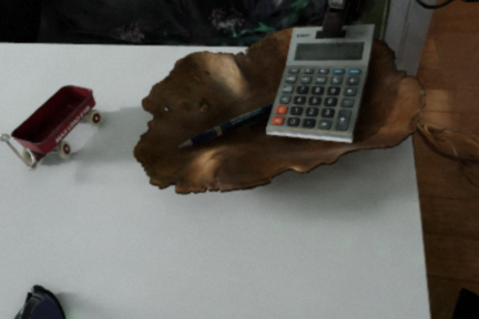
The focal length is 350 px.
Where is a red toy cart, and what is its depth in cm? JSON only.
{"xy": [37, 132], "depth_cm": 43.1}
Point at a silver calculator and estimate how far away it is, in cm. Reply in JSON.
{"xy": [328, 89], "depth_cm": 39.0}
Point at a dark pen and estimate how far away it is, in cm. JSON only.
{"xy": [247, 119], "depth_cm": 41.0}
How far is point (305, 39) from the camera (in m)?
0.42
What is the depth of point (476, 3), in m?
1.90
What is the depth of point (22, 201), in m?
0.40
